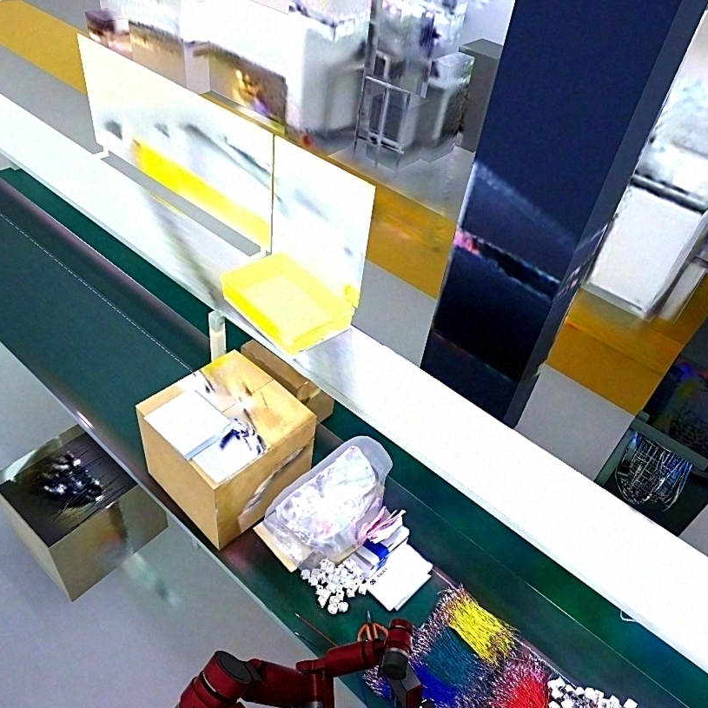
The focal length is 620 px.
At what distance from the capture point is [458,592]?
6.503 feet

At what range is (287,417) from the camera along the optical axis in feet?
6.521

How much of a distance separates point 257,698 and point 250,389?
96.5cm

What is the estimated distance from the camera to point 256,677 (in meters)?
1.327

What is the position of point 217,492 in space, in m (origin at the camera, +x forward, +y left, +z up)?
(1.796, 0.397, -0.407)

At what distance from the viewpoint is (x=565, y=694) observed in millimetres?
1772

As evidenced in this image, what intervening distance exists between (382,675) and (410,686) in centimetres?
13.7

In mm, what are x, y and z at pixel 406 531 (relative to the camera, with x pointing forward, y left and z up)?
(2009, -167, -575)

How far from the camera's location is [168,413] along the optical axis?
192.4 centimetres

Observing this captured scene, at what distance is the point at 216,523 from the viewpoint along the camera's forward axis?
1.897 meters

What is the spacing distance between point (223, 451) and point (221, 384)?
0.281 meters

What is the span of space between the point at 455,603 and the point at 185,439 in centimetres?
98.4

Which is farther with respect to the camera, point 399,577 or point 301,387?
point 301,387

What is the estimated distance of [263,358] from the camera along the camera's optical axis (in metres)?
2.243

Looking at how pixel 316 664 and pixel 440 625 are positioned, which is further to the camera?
pixel 440 625

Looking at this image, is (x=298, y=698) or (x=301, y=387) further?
(x=301, y=387)

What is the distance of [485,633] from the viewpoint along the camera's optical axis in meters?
1.901
